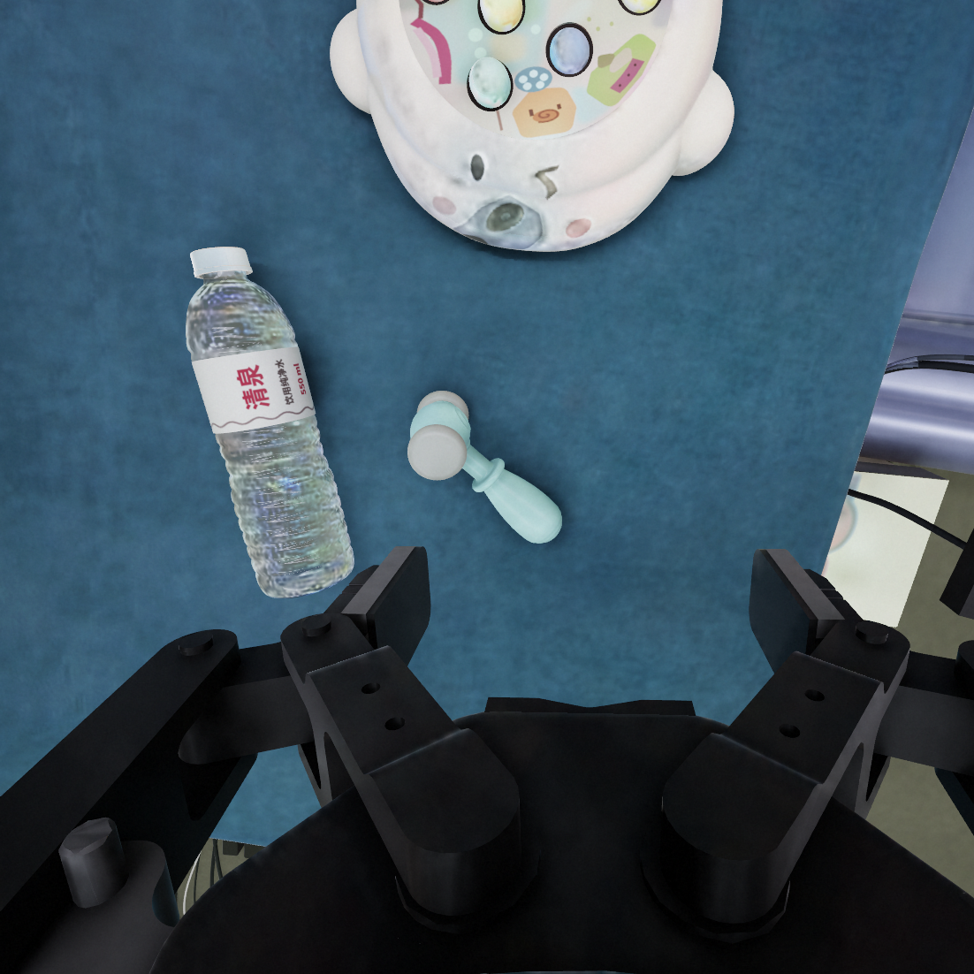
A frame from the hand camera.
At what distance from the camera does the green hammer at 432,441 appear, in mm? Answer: Approx. 333 mm.
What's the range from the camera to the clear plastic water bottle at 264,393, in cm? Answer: Approx. 35.1 cm.
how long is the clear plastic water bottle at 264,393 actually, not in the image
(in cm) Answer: Approx. 20.4 cm.
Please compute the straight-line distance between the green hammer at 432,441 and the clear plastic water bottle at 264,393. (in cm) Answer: Approx. 11.0 cm.
